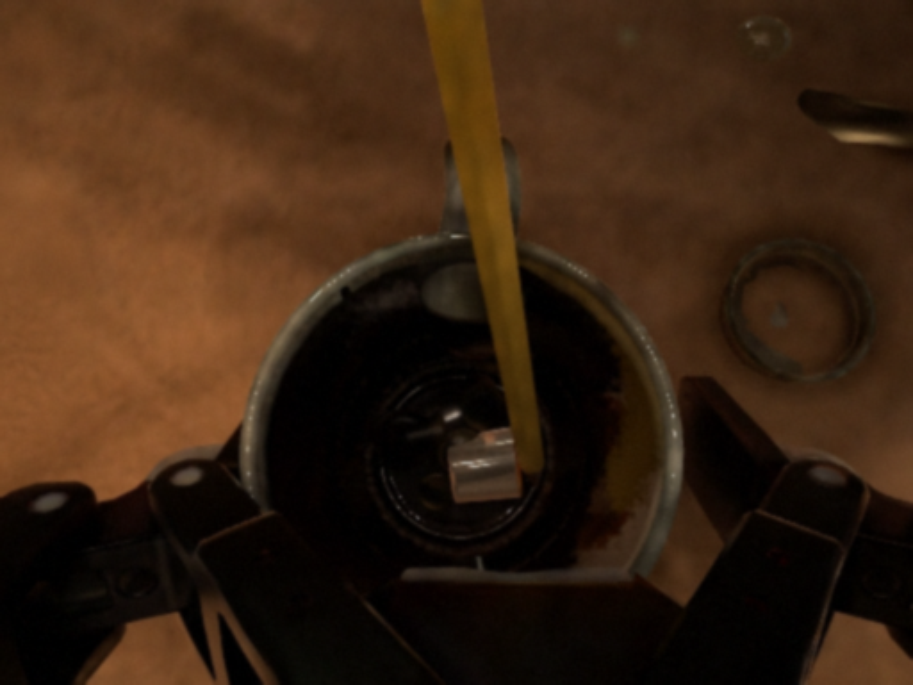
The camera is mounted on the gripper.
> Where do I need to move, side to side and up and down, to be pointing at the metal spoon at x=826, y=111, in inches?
right: 4.7 and up: 2.6
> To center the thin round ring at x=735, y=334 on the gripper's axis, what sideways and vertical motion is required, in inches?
right: 3.1 and up: 0.1
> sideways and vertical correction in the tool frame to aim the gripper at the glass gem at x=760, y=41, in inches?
right: 3.9 and up: 3.5
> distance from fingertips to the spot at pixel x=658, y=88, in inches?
5.3
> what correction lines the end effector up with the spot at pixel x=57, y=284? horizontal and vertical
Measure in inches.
left: 5.5 and up: 0.5
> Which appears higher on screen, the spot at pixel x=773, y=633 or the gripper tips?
The gripper tips
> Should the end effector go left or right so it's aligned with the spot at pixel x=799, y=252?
right
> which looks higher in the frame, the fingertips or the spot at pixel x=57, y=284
The spot at pixel x=57, y=284
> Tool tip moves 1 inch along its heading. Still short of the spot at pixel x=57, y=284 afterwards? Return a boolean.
True
